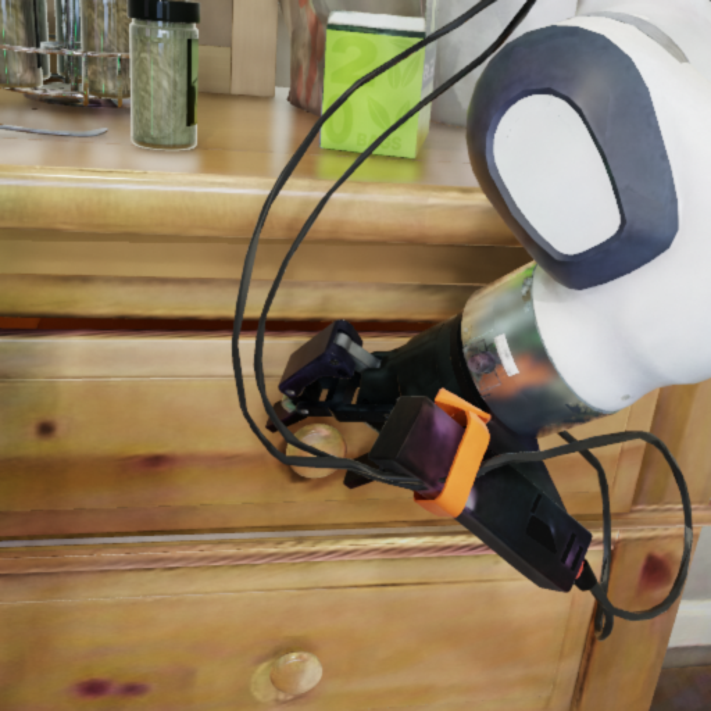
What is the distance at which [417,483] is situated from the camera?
1.296 feet

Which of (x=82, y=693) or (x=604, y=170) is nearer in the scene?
(x=604, y=170)

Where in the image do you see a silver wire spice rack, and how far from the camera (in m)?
(70,96), 0.656 m

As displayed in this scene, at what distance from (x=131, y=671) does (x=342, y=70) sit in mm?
494

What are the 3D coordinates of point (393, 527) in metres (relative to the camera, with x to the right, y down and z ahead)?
(0.030, 0.133, 0.658)

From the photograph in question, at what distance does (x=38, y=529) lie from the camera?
600 millimetres

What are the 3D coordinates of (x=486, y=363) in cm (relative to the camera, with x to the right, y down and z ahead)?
(6.5, 0.4, 41.9)

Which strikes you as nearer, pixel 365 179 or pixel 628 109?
pixel 628 109

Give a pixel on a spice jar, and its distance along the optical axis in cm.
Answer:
(174, 64), 53.2 cm

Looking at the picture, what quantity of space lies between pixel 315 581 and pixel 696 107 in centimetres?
47.6

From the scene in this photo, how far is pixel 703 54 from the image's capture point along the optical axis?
39.2cm

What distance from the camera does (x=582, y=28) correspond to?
348 mm

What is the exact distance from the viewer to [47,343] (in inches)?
21.56

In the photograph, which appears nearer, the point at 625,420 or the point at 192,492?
the point at 192,492

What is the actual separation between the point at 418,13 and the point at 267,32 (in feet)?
0.594

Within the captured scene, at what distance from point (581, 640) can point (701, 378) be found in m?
0.456

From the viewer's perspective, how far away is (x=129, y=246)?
53.0 centimetres

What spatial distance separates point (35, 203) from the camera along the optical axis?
19.00 inches

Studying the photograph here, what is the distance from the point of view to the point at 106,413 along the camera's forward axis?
1.861ft
